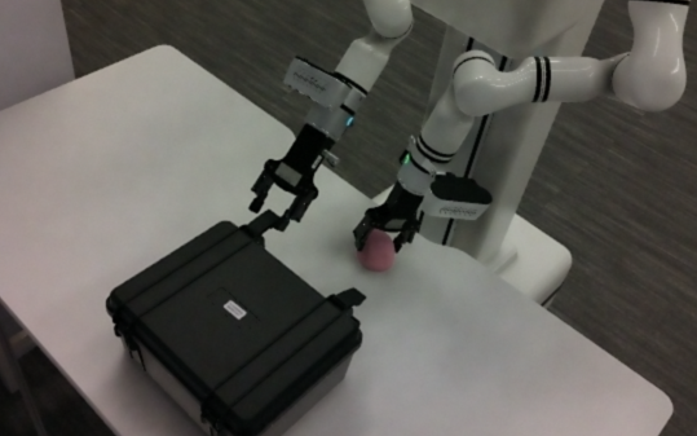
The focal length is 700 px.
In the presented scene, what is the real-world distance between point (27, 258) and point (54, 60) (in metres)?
0.483

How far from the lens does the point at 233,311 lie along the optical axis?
895 millimetres

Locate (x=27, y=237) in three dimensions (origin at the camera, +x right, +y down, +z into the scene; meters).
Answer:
(-0.508, 0.031, 1.099)

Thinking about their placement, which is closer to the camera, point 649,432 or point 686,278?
point 649,432

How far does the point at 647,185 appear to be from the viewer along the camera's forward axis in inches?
99.92

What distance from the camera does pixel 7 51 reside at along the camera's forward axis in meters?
1.272

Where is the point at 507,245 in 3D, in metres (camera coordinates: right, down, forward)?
(0.394, 0.067, 1.755)

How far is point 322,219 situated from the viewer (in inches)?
47.41

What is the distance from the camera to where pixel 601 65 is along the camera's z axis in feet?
2.999

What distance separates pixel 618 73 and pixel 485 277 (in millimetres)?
400

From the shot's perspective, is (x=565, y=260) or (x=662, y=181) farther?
(x=662, y=181)

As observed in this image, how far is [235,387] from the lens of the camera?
820 millimetres

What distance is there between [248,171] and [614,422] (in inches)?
28.24

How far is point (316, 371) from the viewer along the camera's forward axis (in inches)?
33.88

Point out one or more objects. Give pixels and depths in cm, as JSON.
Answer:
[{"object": "black box", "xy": [232, 294], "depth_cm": 91.2}]

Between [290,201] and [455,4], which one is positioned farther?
[290,201]

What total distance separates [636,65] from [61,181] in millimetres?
913

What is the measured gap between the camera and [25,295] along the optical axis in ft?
3.359
